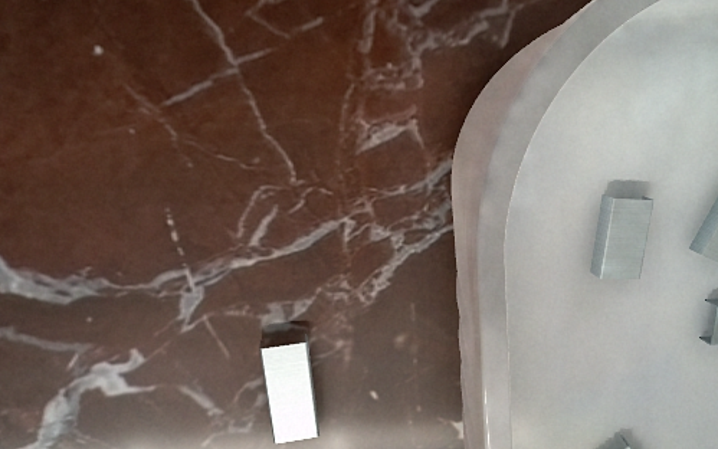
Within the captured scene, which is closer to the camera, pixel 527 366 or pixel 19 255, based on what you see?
pixel 19 255

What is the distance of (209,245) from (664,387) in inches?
5.72

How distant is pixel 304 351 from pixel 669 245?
0.111 m

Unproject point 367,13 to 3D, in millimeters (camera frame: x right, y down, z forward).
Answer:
(2, -53, 169)

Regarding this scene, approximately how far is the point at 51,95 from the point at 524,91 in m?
0.115

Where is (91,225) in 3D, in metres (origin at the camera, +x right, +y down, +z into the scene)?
(-0.067, 0.000, 0.173)

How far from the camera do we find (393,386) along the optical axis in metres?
0.195

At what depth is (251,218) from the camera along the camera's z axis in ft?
0.583

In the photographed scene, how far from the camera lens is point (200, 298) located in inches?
7.14

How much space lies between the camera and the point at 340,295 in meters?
0.186

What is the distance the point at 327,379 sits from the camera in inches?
7.54

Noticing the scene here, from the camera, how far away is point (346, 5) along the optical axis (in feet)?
0.550

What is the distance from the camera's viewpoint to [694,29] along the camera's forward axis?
17.4 cm

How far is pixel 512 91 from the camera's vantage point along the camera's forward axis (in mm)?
117

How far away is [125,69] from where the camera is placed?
6.52 inches

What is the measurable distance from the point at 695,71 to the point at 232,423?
163 mm

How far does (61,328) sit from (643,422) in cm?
17.5

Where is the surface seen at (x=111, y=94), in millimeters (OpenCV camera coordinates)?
(-59, -31, 167)

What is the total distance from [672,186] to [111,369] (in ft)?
0.541

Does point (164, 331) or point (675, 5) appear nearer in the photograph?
point (675, 5)
